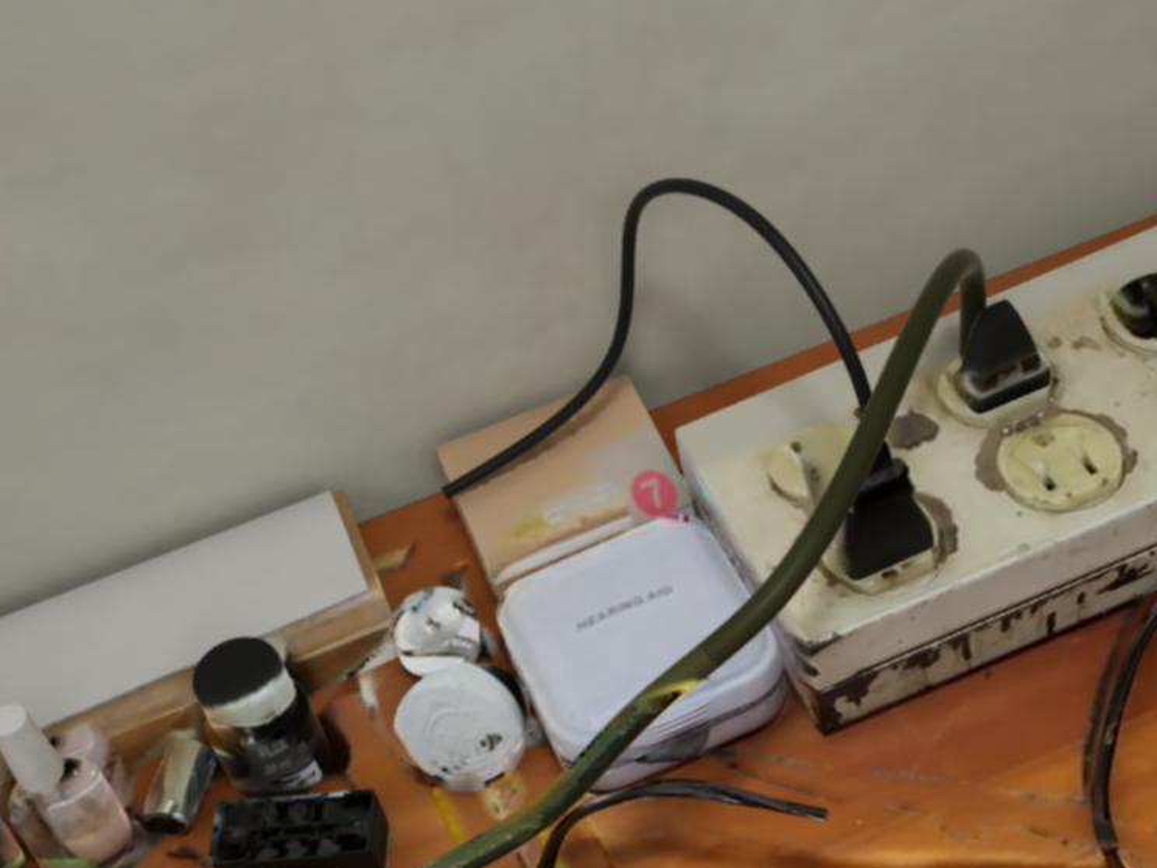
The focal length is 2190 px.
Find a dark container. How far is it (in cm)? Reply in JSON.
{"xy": [255, 756], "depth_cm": 64.1}
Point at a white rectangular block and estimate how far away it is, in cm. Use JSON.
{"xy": [94, 635], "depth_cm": 69.2}
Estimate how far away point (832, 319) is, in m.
0.56
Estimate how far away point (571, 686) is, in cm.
62.5
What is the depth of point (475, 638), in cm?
66.5
